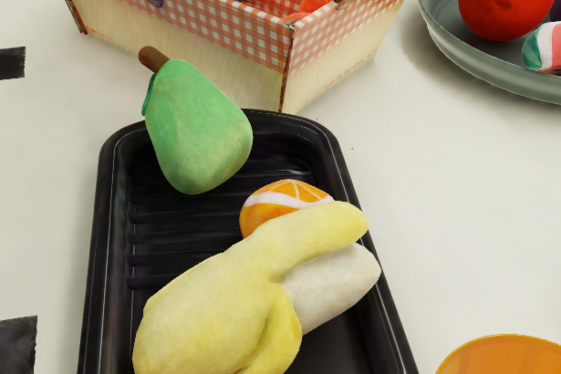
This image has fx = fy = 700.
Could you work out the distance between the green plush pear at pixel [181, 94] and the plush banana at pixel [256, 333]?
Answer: Around 15.2 centimetres
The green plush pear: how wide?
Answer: Around 5.4 centimetres
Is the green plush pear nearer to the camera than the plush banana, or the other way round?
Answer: The plush banana
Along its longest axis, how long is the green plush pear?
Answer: Around 8.2 centimetres
